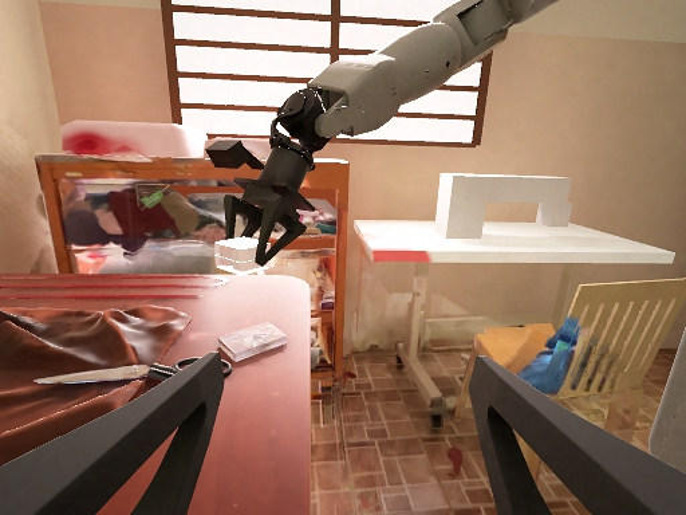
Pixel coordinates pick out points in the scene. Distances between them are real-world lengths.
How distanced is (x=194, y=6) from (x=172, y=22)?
0.116 m

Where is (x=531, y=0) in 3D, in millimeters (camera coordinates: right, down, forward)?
(308, -420, 589)

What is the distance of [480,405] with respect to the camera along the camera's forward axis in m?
0.106

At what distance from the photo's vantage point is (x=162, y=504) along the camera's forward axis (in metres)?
0.088

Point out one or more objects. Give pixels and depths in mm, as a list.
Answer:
- black handled scissors [90,377]: 393 mm
- clear pin box [275,338]: 483 mm
- chair [610,294]: 970 mm
- translucent plastic box [240,248]: 432 mm

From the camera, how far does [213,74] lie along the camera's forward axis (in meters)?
1.571

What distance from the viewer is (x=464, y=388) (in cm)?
149.9

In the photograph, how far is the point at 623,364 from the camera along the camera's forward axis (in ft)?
3.655

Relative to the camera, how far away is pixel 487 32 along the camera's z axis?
0.654 meters

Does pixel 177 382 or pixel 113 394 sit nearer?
pixel 177 382

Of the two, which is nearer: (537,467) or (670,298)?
(670,298)

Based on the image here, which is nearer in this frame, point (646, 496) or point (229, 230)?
point (646, 496)

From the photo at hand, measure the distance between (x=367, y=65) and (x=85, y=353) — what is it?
1.764 feet

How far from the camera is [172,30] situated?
1.509m

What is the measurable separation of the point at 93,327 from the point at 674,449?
0.686m

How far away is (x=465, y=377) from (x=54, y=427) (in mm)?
1439

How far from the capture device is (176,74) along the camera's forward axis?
1557 mm

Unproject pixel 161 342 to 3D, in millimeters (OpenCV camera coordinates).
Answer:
(-243, 114, 481)
